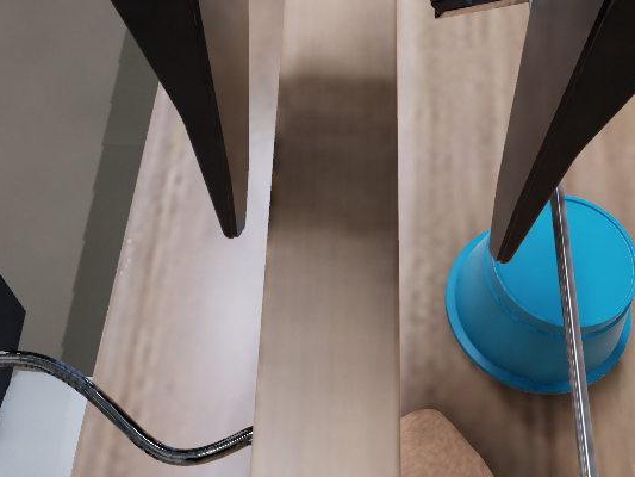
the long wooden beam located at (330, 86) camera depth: 19.4 centimetres
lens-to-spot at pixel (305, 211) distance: 17.8 centimetres
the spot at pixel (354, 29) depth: 20.2 centimetres
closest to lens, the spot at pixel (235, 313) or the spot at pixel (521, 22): the spot at pixel (235, 313)
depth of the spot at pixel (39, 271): 129.4 centimetres
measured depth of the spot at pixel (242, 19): 17.2 centimetres
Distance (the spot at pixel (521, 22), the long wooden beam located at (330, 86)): 25.5 centimetres
